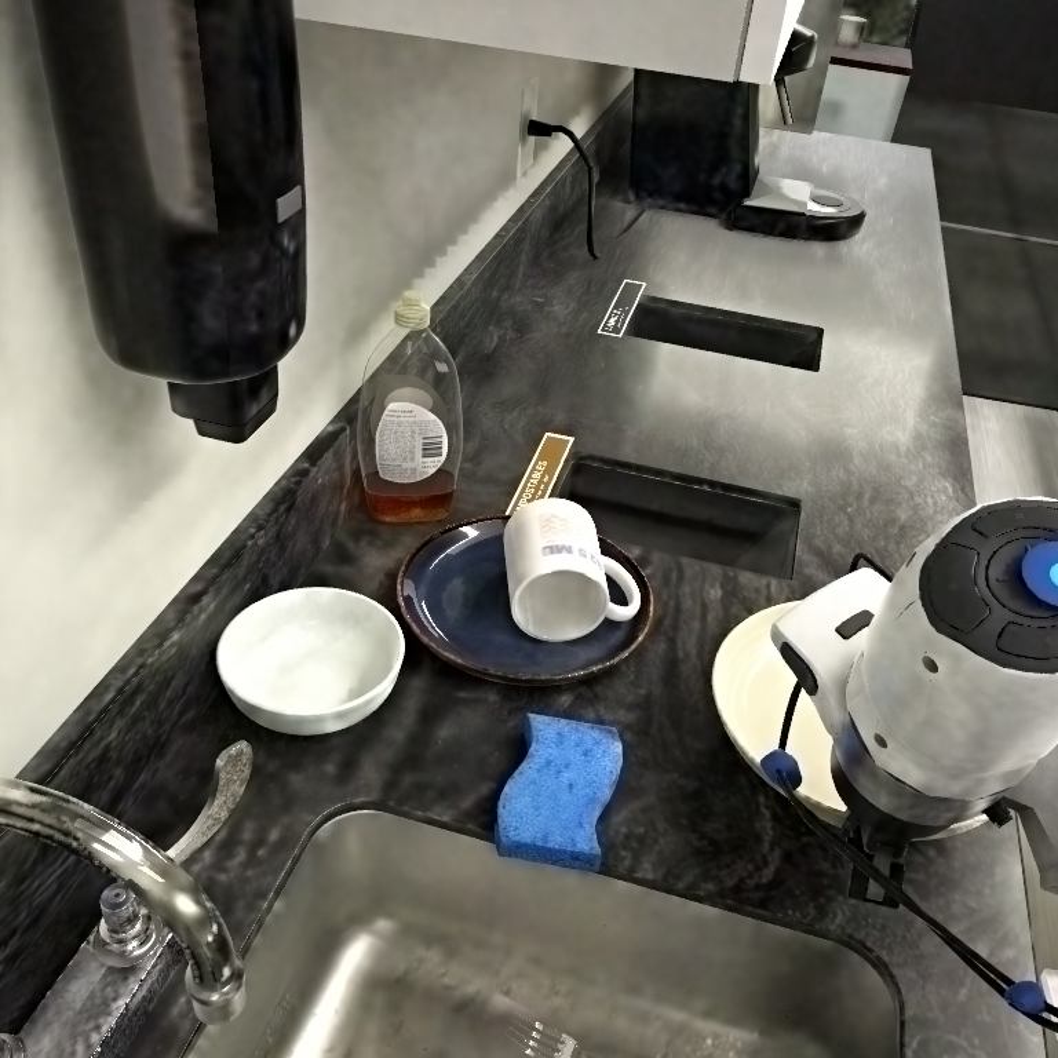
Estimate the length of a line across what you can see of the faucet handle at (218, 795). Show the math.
Real size ≈ 7.8 cm
Edge pixels: (183, 860), (247, 743)
Size in pixels = √((247 − 183)² + (860 − 743)²) = 133 px
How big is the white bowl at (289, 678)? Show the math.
Real size ≈ 13.6 cm
Edge pixels: (225, 689), (400, 630)
Size in pixels = √((400 − 225)² + (689 − 630)²) = 185 px
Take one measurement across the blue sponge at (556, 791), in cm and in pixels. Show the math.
Real size ≈ 7.5 cm
Edge pixels: (505, 782), (608, 801)
Size in pixels = √((608 − 505)² + (801 − 782)²) = 105 px
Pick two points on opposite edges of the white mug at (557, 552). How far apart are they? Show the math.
Real size ≈ 12.0 cm
Edge pixels: (539, 500), (586, 633)
Size in pixels = √((586 − 539)² + (633 − 500)²) = 141 px
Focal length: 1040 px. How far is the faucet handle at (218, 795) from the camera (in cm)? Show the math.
Distance = focal length × real size ÷ size in pixels = 1040 × 7.8 ÷ 133 = 61.0 cm
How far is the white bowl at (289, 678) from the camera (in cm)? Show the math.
Distance = focal length × real size ÷ size in pixels = 1040 × 13.6 ÷ 185 = 76.5 cm
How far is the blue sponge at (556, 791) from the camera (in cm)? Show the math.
Distance = focal length × real size ÷ size in pixels = 1040 × 7.5 ÷ 105 = 74.3 cm
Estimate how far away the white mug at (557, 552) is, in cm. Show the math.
Distance = focal length × real size ÷ size in pixels = 1040 × 12.0 ÷ 141 = 88.5 cm
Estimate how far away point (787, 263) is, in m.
1.615
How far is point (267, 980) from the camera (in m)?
0.687
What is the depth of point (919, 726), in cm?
41.2
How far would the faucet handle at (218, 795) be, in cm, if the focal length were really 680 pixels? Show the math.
Distance = focal length × real size ÷ size in pixels = 680 × 7.8 ÷ 133 = 39.9 cm
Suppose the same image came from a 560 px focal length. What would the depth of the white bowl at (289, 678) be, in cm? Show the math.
Distance = focal length × real size ÷ size in pixels = 560 × 13.6 ÷ 185 = 41.2 cm
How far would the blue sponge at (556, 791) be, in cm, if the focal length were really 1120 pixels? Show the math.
Distance = focal length × real size ÷ size in pixels = 1120 × 7.5 ÷ 105 = 80.0 cm
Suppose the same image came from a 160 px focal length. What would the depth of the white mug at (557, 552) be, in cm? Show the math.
Distance = focal length × real size ÷ size in pixels = 160 × 12.0 ÷ 141 = 13.6 cm
